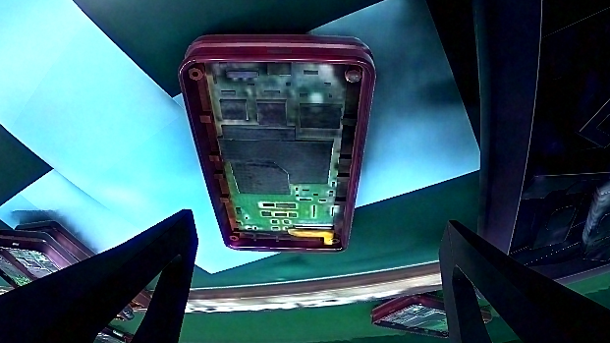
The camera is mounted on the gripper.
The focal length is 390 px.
Where do I need to move, side to side and up and down, to be pointing at the surface at (9, 278)? (in centimeters) Reply in plain English. To point right at the surface at (9, 278), I need to shift 30.5 centimetres to the left and 15.8 centimetres down.
How far in front of the tool tip does the surface at (9, 278) sit along the tool axis, ignoring sideways offset? (in centimeters) Reply in plain English. In the gripper's forward direction, the gap from the tips to the surface at (9, 278) measures 7.9 centimetres.
